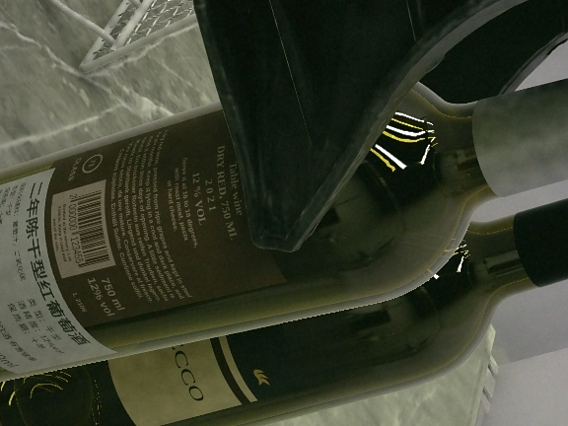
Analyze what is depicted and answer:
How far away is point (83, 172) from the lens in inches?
17.39

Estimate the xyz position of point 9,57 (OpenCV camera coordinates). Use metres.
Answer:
(-0.133, -0.075, 0.663)

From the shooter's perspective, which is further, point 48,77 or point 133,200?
point 48,77

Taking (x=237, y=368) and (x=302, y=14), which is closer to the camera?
(x=302, y=14)

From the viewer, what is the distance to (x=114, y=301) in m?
0.434

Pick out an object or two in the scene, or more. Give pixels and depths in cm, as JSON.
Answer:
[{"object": "wire wine rack", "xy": [180, 24], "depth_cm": 67.4}]

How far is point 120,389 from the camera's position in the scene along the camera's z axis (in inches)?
21.43

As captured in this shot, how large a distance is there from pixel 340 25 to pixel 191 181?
0.073m

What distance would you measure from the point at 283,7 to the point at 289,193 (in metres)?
0.055

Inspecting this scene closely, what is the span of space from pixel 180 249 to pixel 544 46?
13.1cm

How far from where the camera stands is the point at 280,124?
0.386 metres

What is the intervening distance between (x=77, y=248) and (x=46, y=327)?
0.113 feet

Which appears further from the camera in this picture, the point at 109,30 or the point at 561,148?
the point at 109,30

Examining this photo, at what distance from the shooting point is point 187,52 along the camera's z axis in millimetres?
814

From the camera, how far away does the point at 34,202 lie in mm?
448

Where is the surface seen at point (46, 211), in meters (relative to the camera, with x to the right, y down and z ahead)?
(-0.077, 0.000, 0.443)

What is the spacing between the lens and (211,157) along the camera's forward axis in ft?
1.350

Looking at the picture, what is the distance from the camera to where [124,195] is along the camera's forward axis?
42.6cm
